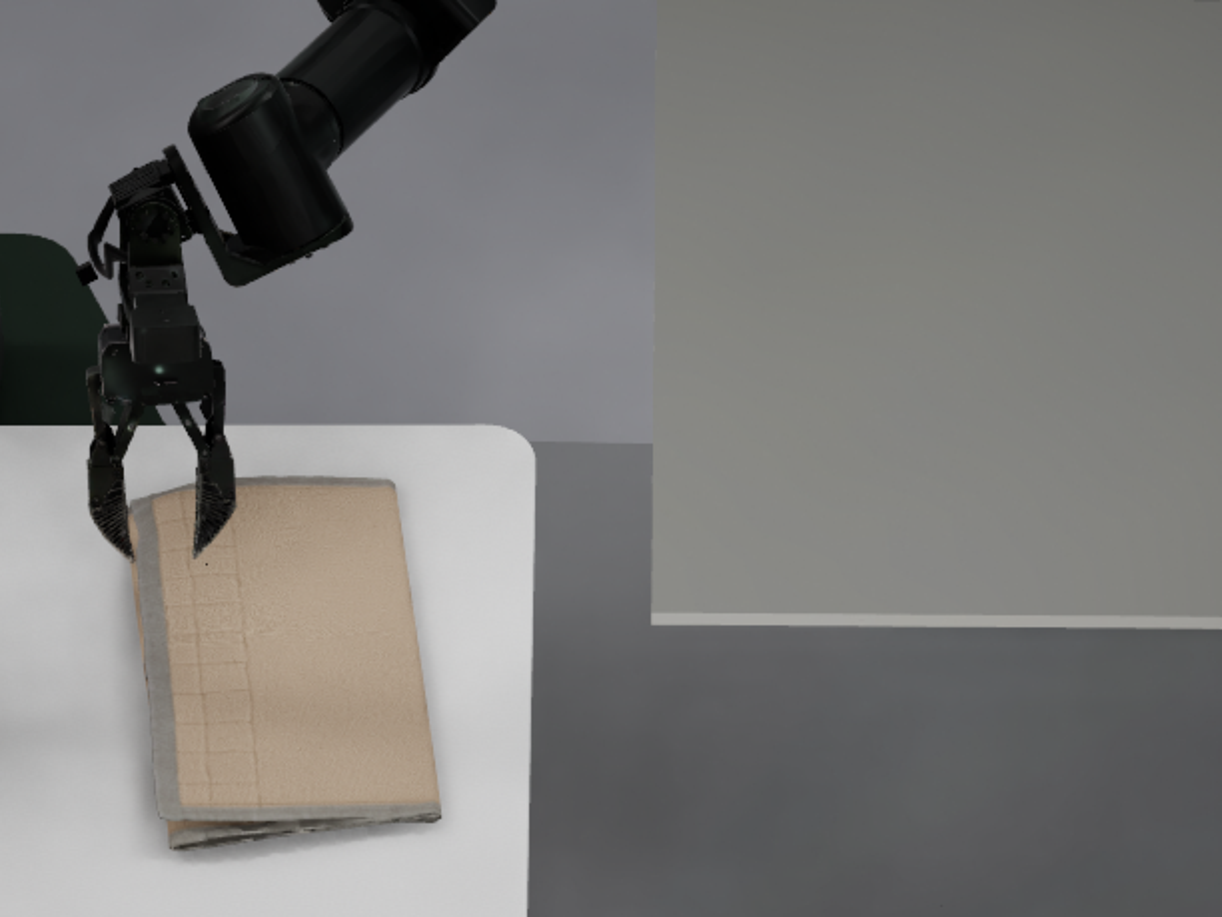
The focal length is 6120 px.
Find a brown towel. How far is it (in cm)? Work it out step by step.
Position in the image: (274, 658)
Edge pixels: (143, 672), (417, 640)
Size in the image = sqrt((417 - 143)**2 + (672 - 640)**2) = 276 px
Actual size ~ 20.5 cm
Depth = focal length * actual size / size in the image = 6120 * 20.5 / 276 = 454.6 cm
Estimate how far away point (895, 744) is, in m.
5.51
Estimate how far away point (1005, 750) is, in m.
5.50
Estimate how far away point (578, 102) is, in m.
6.08
